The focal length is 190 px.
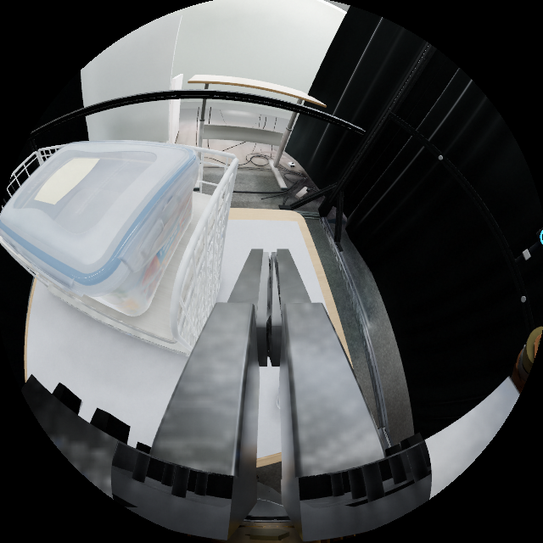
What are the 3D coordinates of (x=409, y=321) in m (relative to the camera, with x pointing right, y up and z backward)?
(0.914, -0.335, -1.009)

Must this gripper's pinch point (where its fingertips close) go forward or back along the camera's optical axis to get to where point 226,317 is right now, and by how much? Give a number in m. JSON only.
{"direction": "back", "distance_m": 0.044}

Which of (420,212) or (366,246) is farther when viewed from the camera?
(366,246)

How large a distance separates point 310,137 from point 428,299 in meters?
1.557

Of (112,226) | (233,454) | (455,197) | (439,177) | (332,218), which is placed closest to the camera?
(233,454)

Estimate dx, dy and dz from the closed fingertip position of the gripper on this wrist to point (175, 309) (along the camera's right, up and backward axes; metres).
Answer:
(-0.049, -0.020, -0.015)

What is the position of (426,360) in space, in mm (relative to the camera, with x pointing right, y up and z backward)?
(996, -570, -851)

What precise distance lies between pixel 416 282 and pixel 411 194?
1.771 feet

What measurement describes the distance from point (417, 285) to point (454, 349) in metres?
0.482

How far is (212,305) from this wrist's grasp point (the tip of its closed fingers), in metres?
0.280

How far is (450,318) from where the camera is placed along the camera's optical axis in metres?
0.715

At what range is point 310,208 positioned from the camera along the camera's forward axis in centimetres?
149.8

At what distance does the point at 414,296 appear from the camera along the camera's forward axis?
97.9 centimetres

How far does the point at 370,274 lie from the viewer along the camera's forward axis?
134.2 centimetres

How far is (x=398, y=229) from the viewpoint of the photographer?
1.047 meters

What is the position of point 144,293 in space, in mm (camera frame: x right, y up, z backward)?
(-81, -14, -104)

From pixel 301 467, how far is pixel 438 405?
5.031 ft

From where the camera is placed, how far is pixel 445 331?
74.2 cm

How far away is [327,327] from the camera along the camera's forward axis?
0.090 ft

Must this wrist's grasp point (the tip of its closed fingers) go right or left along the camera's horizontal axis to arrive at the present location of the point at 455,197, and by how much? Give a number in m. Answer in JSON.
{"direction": "right", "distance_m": 0.992}

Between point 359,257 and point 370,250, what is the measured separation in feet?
0.392

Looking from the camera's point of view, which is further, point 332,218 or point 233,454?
point 332,218

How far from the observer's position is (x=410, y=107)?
0.656 metres

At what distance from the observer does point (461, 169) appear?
1.727ft

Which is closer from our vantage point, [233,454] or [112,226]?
[233,454]

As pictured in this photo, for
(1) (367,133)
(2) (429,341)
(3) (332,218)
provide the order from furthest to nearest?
(3) (332,218) > (1) (367,133) > (2) (429,341)

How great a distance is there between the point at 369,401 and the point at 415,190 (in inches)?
50.74
